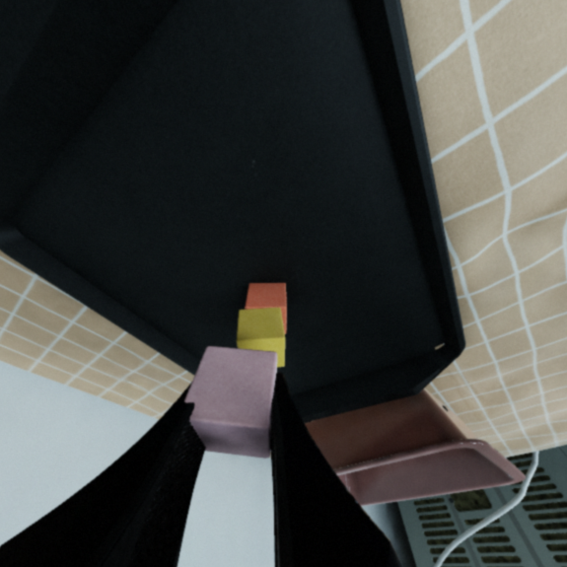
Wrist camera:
how far forward along the gripper's axis is the orange cube @ column 255, row 292 relative to the finger tips
Answer in metres. No need to be exact. Answer in JSON. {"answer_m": 0.10}
